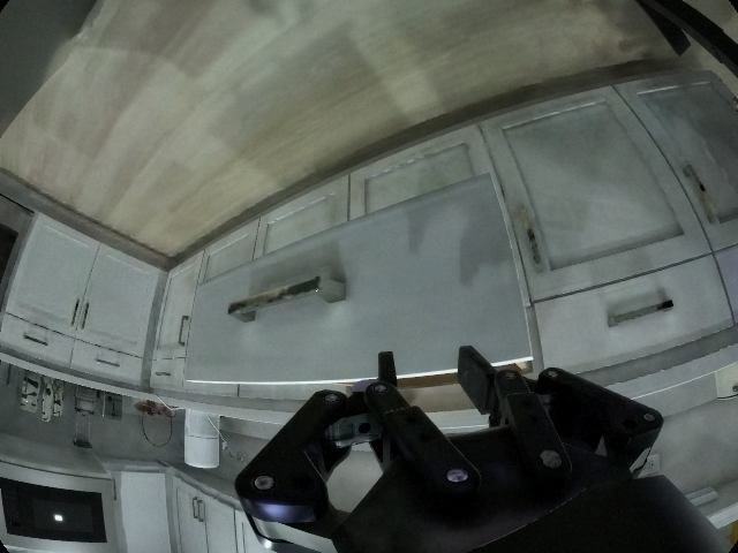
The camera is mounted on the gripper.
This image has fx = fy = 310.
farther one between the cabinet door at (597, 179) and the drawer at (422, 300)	cabinet door
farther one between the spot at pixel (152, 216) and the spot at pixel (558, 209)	spot at pixel (152, 216)
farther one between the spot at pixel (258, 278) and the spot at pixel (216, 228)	spot at pixel (216, 228)
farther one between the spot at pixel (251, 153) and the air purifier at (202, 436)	air purifier at (202, 436)
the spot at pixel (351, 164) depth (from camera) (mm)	1189
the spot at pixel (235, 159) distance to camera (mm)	1119
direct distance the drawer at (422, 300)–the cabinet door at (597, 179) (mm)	663
